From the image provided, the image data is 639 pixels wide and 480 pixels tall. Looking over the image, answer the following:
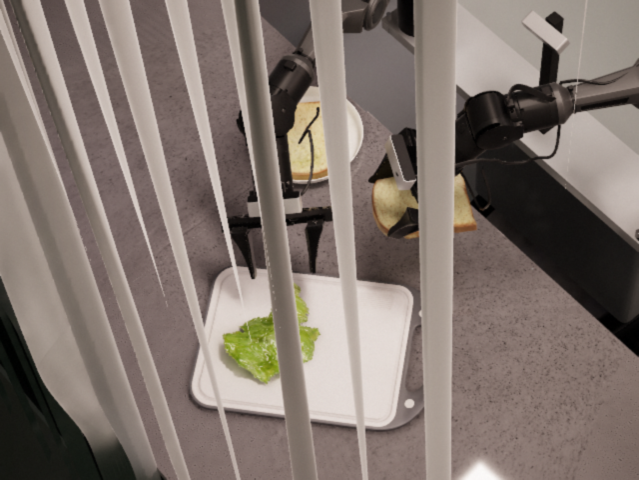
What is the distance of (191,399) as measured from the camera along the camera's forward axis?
2.370 m

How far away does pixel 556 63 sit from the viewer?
8.507ft

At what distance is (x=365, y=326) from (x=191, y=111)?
0.482m

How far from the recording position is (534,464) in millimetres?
2291

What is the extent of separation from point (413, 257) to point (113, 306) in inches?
17.73

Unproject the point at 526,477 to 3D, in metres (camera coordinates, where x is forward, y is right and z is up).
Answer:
(2.281, 0.284, -0.325)

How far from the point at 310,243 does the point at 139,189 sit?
34.1 cm

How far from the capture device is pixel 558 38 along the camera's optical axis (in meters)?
2.483

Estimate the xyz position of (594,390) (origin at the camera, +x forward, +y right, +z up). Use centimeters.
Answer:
(234.5, 38.7, -21.1)

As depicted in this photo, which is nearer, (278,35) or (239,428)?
(239,428)

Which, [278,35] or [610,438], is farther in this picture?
[278,35]

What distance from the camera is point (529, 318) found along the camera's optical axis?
7.908 ft

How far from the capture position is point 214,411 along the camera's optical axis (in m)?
2.358

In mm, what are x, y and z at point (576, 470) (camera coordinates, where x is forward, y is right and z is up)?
(2283, 352, -315)

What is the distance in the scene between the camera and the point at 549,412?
91.75 inches

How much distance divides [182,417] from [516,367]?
0.480 meters

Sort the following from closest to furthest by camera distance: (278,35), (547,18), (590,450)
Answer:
(590,450) → (547,18) → (278,35)

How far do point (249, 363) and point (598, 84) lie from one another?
624mm

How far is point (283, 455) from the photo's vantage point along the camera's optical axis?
2.317 meters

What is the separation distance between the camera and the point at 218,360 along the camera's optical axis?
2391mm

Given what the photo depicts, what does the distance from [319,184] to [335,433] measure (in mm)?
418

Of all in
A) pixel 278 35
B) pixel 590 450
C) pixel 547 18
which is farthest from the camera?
pixel 278 35

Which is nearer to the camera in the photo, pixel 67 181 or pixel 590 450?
pixel 590 450
